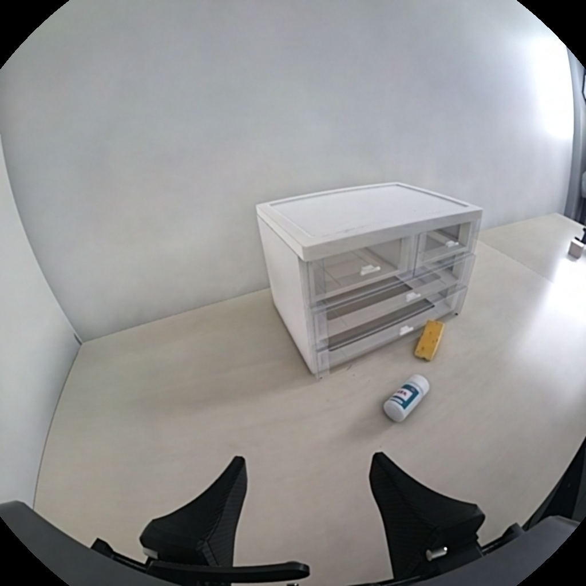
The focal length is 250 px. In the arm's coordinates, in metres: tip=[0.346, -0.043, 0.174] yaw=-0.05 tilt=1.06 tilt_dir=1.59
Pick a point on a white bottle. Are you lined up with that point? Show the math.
White bottle: at (407, 403)
Where the gripper would land if lowered straight down: (321, 510)
Gap right in the picture ~ 0.127 m
Gap up in the picture ~ 0.124 m
Picture right, in the arm's axes = (cos(yaw), sin(yaw)) = (cos(-0.05), sin(-0.05)) = (0.999, -0.050)
Picture up, in the arm's axes = (-sin(yaw), cos(yaw)) = (0.050, 0.999)
Move = gap right * picture right + gap up * picture up = 0.127 * (0.999, -0.050) + 0.124 * (0.050, 0.999) = (0.133, 0.118) m
New position = tip + move = (0.346, -0.043) + (0.133, 0.118) = (0.479, 0.075) m
Distance to move = sqrt(0.133**2 + 0.118**2) = 0.178 m
Lined up (within 0.02 m)? 0.178 >= 0.02, so no
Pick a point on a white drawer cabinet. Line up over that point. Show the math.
White drawer cabinet: at (403, 245)
Where the gripper would land if lowered straight down: (321, 510)
Gap right in the picture ~ 0.146 m
Gap up in the picture ~ 0.266 m
Picture right, in the arm's axes = (cos(yaw), sin(yaw)) = (cos(-0.05), sin(-0.05)) = (0.999, -0.050)
Picture up, in the arm's axes = (-sin(yaw), cos(yaw)) = (0.050, 0.999)
Move = gap right * picture right + gap up * picture up = 0.146 * (0.999, -0.050) + 0.266 * (0.050, 0.999) = (0.159, 0.258) m
New position = tip + move = (0.346, -0.043) + (0.159, 0.258) = (0.505, 0.215) m
Distance to move = sqrt(0.159**2 + 0.258**2) = 0.303 m
Already lined up (within 0.02 m)? 0.303 >= 0.02, so no
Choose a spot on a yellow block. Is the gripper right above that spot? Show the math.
Yellow block: at (429, 339)
Where the gripper would land if lowered straight down: (321, 510)
Gap right in the picture ~ 0.211 m
Gap up in the picture ~ 0.245 m
Picture right, in the arm's axes = (cos(yaw), sin(yaw)) = (cos(-0.05), sin(-0.05)) = (0.999, -0.050)
Picture up, in the arm's axes = (-sin(yaw), cos(yaw)) = (0.050, 0.999)
Move = gap right * picture right + gap up * picture up = 0.211 * (0.999, -0.050) + 0.245 * (0.050, 0.999) = (0.223, 0.234) m
New position = tip + move = (0.346, -0.043) + (0.223, 0.234) = (0.569, 0.191) m
Distance to move = sqrt(0.223**2 + 0.234**2) = 0.323 m
Lined up (within 0.02 m)? 0.323 >= 0.02, so no
